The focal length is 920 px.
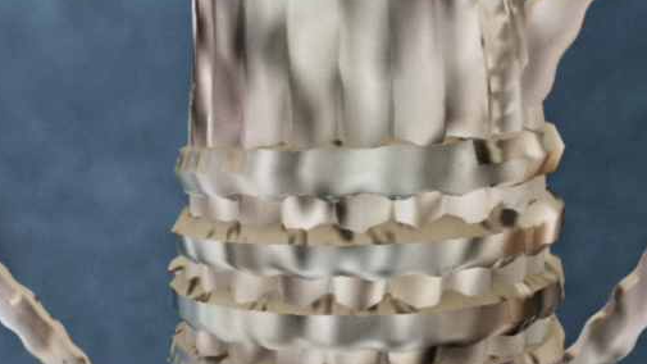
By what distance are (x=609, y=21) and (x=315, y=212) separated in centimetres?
11.7

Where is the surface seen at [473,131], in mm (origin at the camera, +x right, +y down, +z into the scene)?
(16, -5, 98)

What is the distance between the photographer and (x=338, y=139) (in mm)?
98

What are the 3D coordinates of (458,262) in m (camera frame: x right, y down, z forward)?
(0.014, 0.009, 0.099)

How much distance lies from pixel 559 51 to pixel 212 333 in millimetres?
53

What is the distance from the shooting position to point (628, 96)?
200 millimetres

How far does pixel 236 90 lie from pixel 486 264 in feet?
0.110

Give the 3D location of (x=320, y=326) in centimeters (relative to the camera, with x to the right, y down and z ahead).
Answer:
(0.0, 1.6, 10.2)

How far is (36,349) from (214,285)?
61 mm

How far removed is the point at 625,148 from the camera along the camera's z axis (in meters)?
0.206

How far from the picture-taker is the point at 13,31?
0.621 ft

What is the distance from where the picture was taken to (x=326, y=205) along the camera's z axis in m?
0.100

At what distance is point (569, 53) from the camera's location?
196 millimetres

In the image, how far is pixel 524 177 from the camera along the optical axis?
0.332ft

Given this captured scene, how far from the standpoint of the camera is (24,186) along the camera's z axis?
0.672ft

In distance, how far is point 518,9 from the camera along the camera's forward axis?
0.101m
